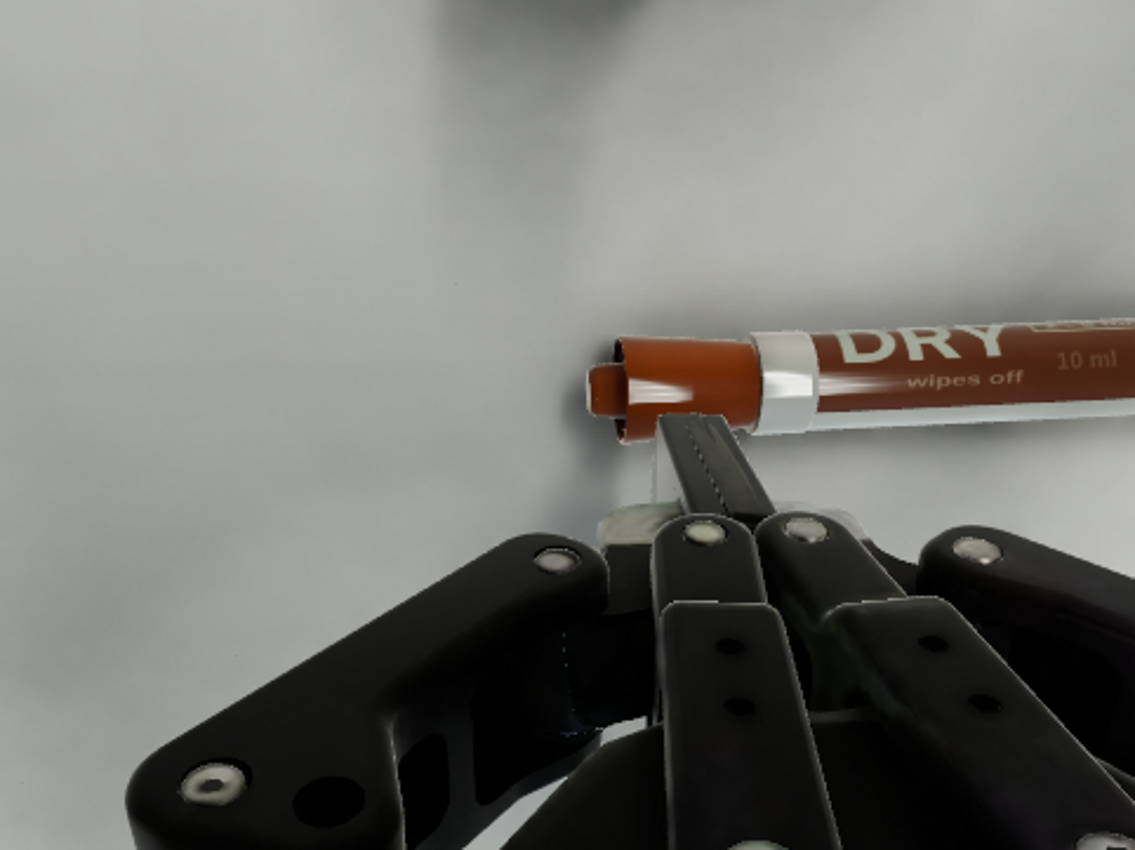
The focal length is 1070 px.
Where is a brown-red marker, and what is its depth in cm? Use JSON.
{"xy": [1072, 352], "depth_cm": 18.3}
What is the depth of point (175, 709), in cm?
22.9
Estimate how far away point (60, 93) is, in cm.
17.0
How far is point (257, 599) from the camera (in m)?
0.217
